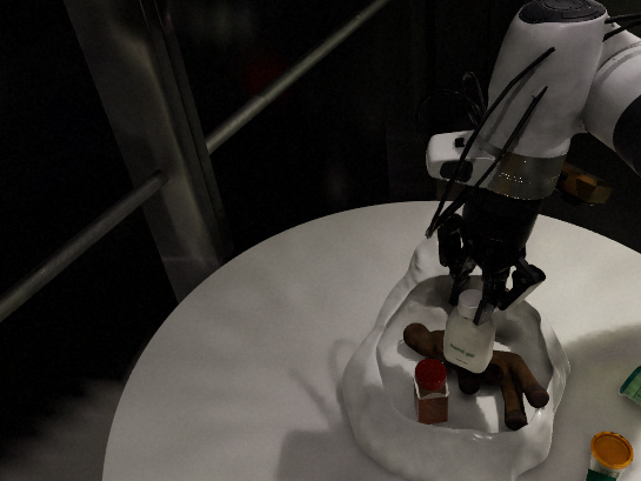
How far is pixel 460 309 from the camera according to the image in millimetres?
761

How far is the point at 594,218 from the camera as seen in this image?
91.66 inches

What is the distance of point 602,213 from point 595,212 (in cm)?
2.3

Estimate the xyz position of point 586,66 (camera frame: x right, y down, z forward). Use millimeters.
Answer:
(230, -151, 564)

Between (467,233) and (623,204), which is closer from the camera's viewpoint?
(467,233)

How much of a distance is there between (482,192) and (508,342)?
0.470m

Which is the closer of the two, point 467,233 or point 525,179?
point 525,179

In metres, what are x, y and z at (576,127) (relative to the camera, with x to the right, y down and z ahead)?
(0.248, -0.109, 0.630)

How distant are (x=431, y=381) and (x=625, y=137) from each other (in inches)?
17.37

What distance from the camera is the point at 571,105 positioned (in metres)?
0.580

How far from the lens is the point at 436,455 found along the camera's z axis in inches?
34.34

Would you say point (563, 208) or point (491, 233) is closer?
point (491, 233)

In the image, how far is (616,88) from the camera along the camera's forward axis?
0.576 metres

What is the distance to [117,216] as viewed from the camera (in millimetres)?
1127

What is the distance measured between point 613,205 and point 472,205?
75.71 inches

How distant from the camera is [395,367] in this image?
3.388 feet

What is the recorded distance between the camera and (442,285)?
103.8 centimetres

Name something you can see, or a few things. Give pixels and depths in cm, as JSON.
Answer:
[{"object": "bottle", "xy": [476, 349], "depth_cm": 78.4}, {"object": "red lid spice jar", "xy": [429, 405], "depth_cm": 91.4}]
